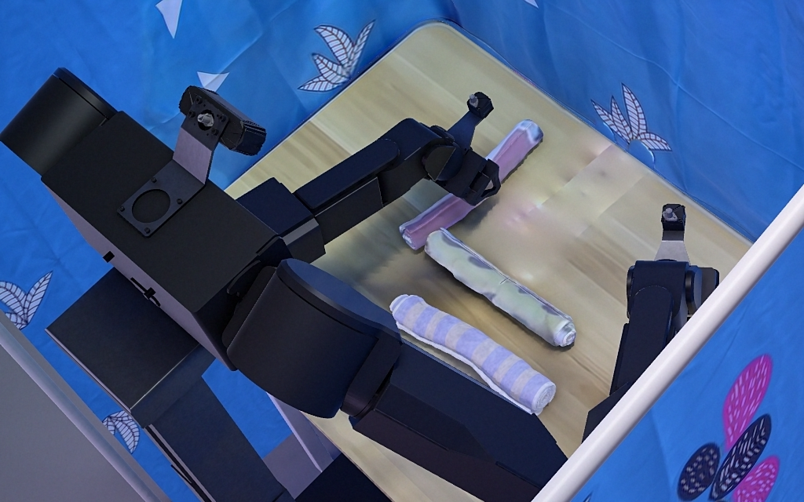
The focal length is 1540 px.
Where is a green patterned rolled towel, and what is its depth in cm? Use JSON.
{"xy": [542, 314], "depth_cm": 207.0}
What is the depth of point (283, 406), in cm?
266.8
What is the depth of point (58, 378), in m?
3.163
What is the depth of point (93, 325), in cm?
159.4
